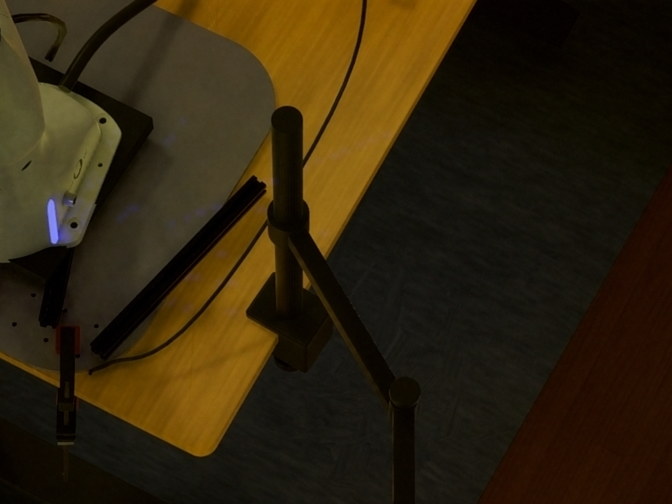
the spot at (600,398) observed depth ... 291 cm
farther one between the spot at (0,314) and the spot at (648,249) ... the spot at (648,249)
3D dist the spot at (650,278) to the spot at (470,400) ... 35 cm
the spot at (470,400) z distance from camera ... 289 cm
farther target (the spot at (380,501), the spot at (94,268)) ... the spot at (380,501)
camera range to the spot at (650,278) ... 299 cm
